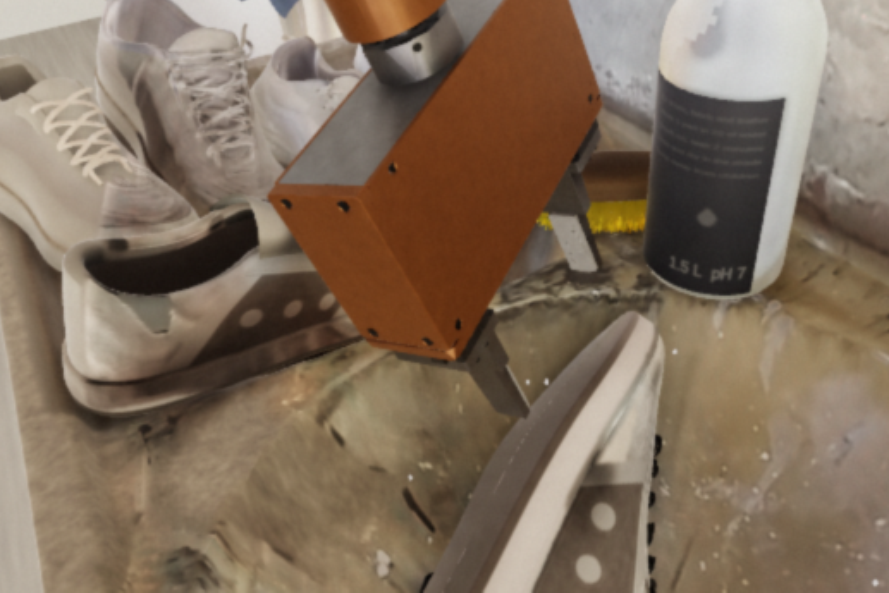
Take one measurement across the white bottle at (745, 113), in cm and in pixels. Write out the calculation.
Actual span ≈ 9.2 cm
Endpoints: (655, 95), (811, 127)
Span in the image = √((811 − 655)² + (127 − 95)²) = 159 px
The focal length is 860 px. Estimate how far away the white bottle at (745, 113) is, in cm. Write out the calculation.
Distance = focal length × actual span ÷ span in the image = 860 × 9.2 ÷ 159 = 49.8 cm
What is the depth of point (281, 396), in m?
0.528
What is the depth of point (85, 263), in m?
0.504
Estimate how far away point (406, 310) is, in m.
0.306
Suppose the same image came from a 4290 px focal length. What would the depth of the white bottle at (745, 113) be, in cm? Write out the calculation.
Distance = focal length × actual span ÷ span in the image = 4290 × 9.2 ÷ 159 = 248.2 cm
